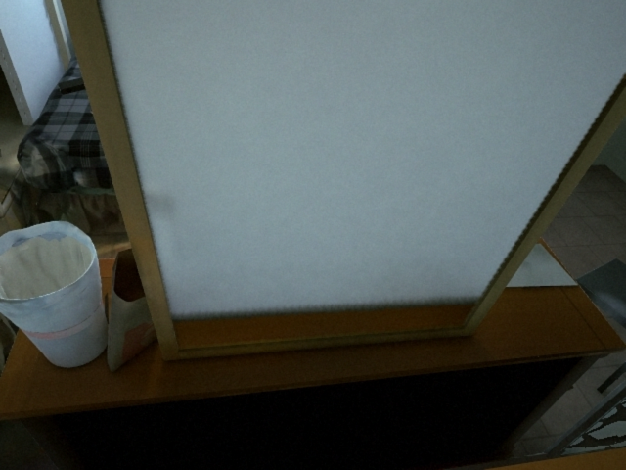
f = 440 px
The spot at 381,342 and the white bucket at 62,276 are ninety centimetres apart.
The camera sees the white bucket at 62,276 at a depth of one hundred fifteen centimetres.
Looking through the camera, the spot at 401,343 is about one hundred thirty-one centimetres away.
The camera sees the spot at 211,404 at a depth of one hundred twenty-one centimetres.
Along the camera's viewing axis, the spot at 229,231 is eighty-eight centimetres out.
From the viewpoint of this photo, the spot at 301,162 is seventy-eight centimetres away.
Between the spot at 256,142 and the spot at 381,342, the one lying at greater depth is the spot at 381,342.
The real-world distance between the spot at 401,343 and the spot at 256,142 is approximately eighty-three centimetres.
